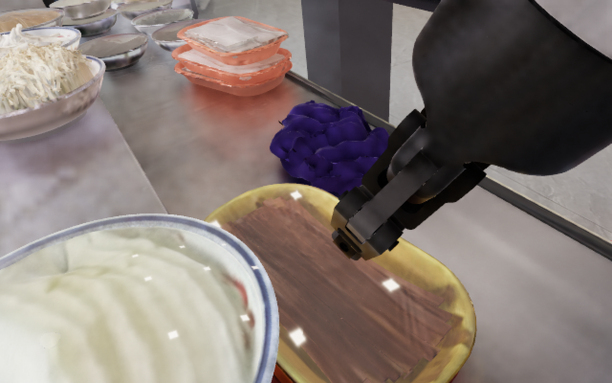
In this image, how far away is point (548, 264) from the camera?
0.33 m

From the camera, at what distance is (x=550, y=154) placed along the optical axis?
0.13m

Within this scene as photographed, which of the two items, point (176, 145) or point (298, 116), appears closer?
point (298, 116)

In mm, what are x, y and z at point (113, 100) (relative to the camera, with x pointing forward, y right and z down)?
(666, -308, -146)

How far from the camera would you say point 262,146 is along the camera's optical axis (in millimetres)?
510

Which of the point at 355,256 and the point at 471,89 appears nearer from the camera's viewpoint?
the point at 471,89

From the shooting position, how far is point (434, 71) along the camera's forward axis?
135 millimetres

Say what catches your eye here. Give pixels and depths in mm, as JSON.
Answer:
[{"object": "orange container", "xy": [263, 84], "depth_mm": 614}]

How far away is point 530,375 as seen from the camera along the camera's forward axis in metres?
0.26

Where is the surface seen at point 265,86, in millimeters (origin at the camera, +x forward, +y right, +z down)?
(621, -61, -156)

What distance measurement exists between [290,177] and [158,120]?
0.26m

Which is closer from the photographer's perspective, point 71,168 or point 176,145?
point 71,168

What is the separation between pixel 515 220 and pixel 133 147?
44.8cm

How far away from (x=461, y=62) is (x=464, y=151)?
29 mm

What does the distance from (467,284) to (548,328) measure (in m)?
0.06

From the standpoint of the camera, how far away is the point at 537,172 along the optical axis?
136 millimetres

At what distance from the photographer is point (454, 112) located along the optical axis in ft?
0.43

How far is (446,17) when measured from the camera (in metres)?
0.13
